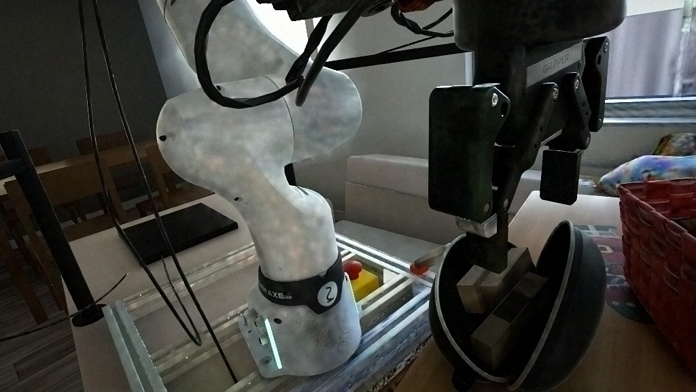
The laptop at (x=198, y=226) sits 112cm from the camera.
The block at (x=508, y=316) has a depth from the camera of 24cm.
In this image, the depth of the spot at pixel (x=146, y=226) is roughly 118cm.
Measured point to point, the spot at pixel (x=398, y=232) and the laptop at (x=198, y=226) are 99cm apart.
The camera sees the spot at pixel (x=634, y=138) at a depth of 147cm.
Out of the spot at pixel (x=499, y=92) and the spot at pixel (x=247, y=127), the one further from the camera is the spot at pixel (x=247, y=127).
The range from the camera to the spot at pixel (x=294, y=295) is 47cm.
